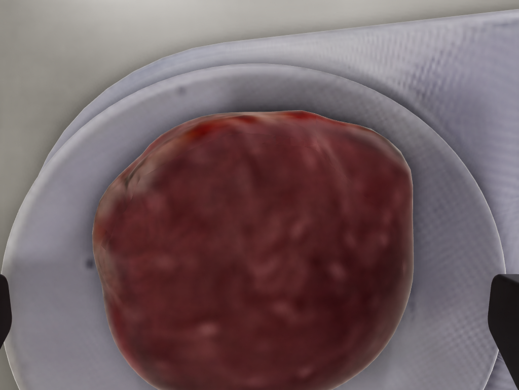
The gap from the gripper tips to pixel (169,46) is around 3.9 inches.
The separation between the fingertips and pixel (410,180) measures 1.8 inches.
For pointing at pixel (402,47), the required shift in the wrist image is up.
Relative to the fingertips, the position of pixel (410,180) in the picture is higher.
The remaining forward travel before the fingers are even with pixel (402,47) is 2.2 inches.
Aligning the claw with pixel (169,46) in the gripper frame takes 1.0 inches left and 1.9 inches up.
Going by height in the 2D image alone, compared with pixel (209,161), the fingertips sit lower.
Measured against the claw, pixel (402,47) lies right.
